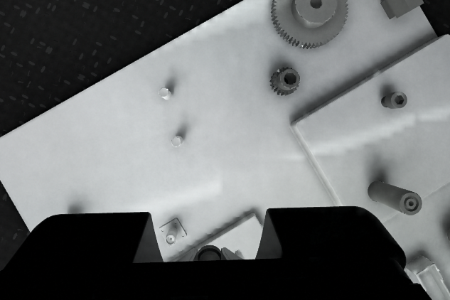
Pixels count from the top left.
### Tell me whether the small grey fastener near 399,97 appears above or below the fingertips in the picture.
Above.

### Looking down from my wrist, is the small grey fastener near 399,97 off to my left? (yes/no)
No.

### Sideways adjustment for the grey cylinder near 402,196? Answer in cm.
Right: 13 cm.

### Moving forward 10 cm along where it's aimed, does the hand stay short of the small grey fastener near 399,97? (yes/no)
No.

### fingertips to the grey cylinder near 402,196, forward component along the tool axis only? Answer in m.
0.04 m.

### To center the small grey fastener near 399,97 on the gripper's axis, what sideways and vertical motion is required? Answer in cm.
Right: 15 cm, then up: 6 cm.

